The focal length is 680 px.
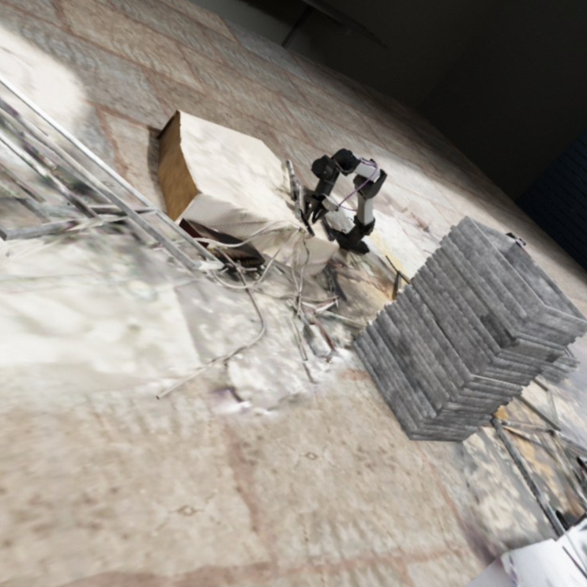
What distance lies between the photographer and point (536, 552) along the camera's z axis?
203.1cm

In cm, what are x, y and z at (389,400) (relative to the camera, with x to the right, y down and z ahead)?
(30.1, 33.8, 218.2)

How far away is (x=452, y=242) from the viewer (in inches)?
83.24

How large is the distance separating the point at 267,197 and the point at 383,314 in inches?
23.34

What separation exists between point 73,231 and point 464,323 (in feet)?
3.73

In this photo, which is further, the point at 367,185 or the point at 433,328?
the point at 367,185

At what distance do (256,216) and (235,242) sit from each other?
0.11 m

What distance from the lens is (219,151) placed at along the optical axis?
246.6 centimetres

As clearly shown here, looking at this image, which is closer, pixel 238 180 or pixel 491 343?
pixel 491 343

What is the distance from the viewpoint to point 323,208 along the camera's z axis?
8.065 ft

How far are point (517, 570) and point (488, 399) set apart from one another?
486 mm

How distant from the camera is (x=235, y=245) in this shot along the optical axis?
2178 millimetres

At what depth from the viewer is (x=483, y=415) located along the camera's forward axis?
222.8 cm

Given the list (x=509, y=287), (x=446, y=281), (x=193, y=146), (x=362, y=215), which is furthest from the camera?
(x=362, y=215)

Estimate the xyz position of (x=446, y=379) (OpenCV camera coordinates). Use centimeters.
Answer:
(45.5, 25.5, 205.7)

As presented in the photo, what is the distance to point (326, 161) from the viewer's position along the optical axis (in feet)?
7.72

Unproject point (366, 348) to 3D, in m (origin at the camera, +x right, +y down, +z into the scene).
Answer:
(0.241, 0.183, 2.289)

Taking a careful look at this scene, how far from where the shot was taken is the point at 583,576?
2103 mm

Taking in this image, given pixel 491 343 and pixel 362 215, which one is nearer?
pixel 491 343

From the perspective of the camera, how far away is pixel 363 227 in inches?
112.17

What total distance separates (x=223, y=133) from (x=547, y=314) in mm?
1399

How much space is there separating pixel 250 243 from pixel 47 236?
2.711 feet

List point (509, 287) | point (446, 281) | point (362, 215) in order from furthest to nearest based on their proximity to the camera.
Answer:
point (362, 215)
point (446, 281)
point (509, 287)
